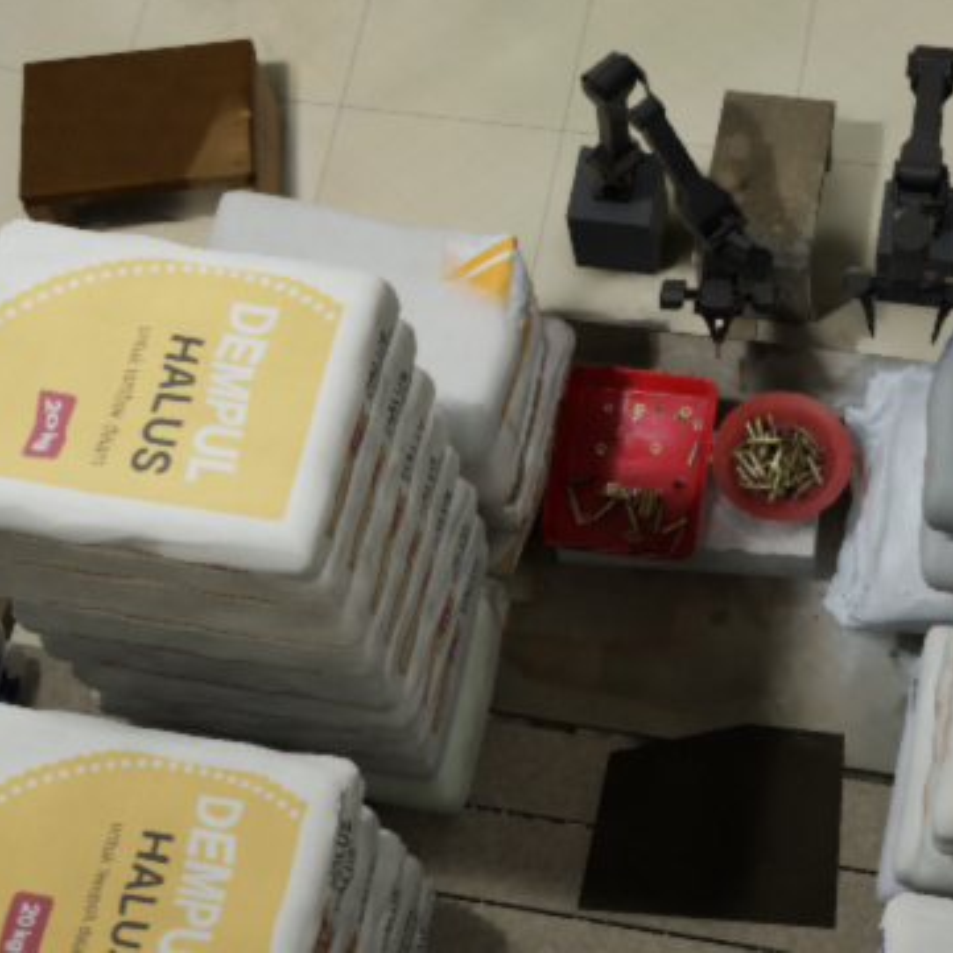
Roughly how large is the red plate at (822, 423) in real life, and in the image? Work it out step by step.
Actual size ~ 21.9 cm
Edge pixels: (734, 505), (830, 409)
Apparent size = sqrt((830 - 734)**2 + (505 - 409)**2) = 136 px
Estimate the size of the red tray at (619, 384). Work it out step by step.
Actual size ~ 30.1 cm
Edge pixels: (616, 554), (642, 369)
Apparent size = sqrt((642 - 616)**2 + (554 - 369)**2) = 187 px
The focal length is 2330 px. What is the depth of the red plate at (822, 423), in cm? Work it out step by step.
Depth = focal length * actual size / apparent size = 2330 * 21.9 / 136 = 375.2 cm
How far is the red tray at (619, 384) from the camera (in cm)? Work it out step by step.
Depth = focal length * actual size / apparent size = 2330 * 30.1 / 187 = 375.0 cm
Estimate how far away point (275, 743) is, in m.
3.253
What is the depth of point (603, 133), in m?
3.698
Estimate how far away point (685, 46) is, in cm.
423.9
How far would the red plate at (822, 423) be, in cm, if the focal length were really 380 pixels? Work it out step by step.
Depth = focal length * actual size / apparent size = 380 * 21.9 / 136 = 61.2 cm
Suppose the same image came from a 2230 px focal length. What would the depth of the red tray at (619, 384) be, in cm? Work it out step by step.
Depth = focal length * actual size / apparent size = 2230 * 30.1 / 187 = 358.9 cm
